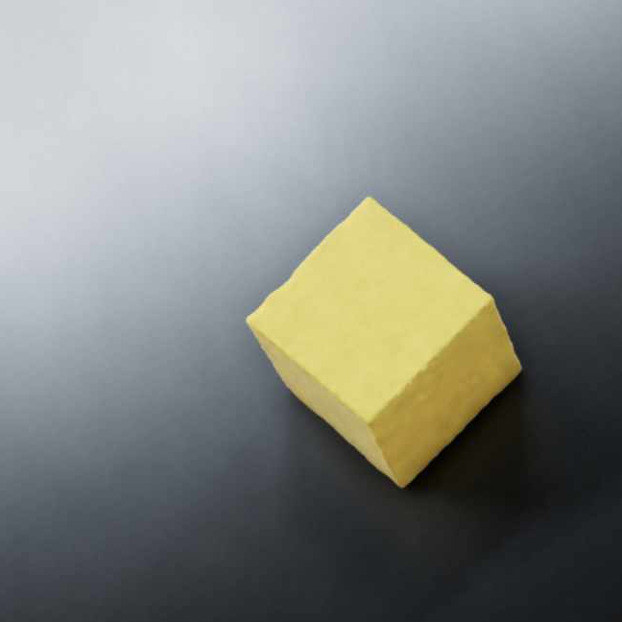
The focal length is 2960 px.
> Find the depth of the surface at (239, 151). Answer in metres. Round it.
0.64
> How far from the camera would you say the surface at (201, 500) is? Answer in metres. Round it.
0.60
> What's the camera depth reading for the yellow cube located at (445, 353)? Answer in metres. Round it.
0.57
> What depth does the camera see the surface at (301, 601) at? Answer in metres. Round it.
0.59
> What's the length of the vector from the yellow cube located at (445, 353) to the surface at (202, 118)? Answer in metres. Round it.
0.10
